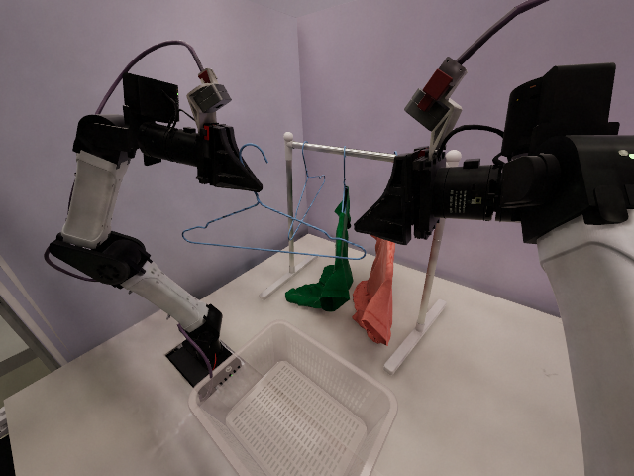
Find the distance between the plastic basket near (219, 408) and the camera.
About 52.8 centimeters.

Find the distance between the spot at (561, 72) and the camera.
About 18.2 centimeters.

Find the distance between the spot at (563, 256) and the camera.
About 14.4 centimeters.

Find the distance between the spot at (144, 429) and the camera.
About 52.0 centimeters.

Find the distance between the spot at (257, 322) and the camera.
About 79.4 centimeters.

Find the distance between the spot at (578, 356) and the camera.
About 13.5 centimeters.

